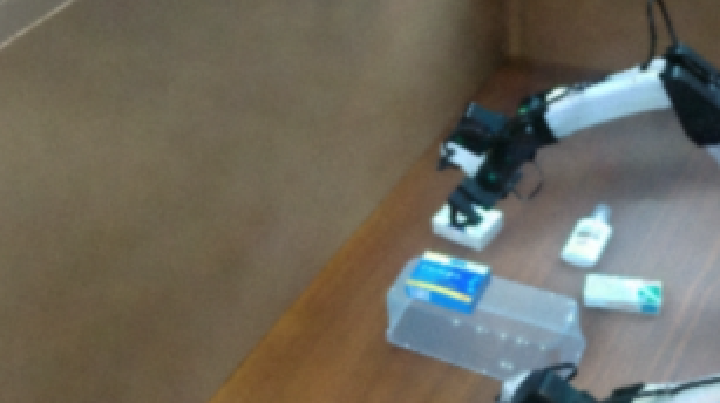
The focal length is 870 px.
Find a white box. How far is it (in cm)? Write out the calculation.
Position in the image: (632, 291)
Opposite edges: (583, 289), (660, 298)
Apparent size = √((660 − 583)² + (298 − 289)²) = 78 px
Actual size ≈ 12.2 cm
Distance from the camera = focal length × actual size ÷ apparent size = 870 × 12.2 ÷ 78 = 136.1 cm
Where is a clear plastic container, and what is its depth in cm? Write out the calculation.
Position in the image: (517, 317)
Opposite edges: (387, 296), (581, 351)
Apparent size = √((581 − 387)² + (351 − 296)²) = 202 px
Actual size ≈ 31.9 cm
Distance from the camera = focal length × actual size ÷ apparent size = 870 × 31.9 ÷ 202 = 137.4 cm
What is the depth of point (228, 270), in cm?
140.1
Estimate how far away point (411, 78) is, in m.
1.73
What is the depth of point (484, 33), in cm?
195.5
